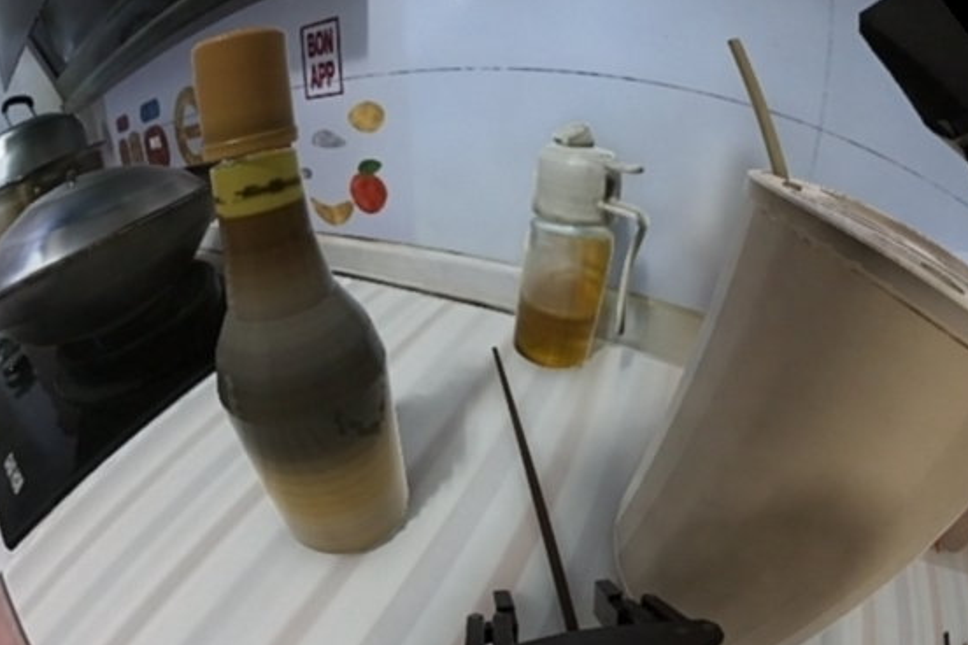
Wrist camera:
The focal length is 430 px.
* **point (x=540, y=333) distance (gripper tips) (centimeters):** 20.9
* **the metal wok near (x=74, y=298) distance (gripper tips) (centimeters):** 38.5
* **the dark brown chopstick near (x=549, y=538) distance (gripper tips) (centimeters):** 4.9
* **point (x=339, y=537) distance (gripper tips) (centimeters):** 11.1
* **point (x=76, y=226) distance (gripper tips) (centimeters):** 44.6
